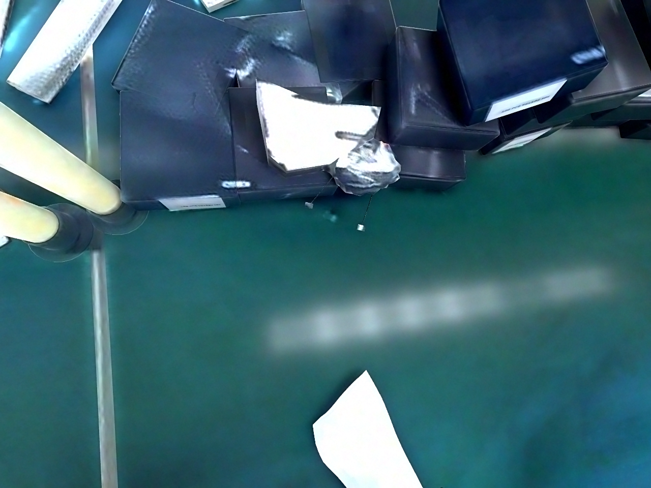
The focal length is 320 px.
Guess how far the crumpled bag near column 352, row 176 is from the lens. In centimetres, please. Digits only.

28.8

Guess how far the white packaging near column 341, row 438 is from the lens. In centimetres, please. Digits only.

28.5

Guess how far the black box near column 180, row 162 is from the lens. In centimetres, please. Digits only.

28.4

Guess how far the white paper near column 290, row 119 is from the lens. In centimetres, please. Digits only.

27.4

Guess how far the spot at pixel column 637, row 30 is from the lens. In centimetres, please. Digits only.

31.3

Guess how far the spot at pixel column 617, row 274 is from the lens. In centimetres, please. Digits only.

38.1

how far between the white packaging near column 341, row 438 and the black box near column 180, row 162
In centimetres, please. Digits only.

28.1

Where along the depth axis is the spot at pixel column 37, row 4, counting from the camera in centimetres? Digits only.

32.3

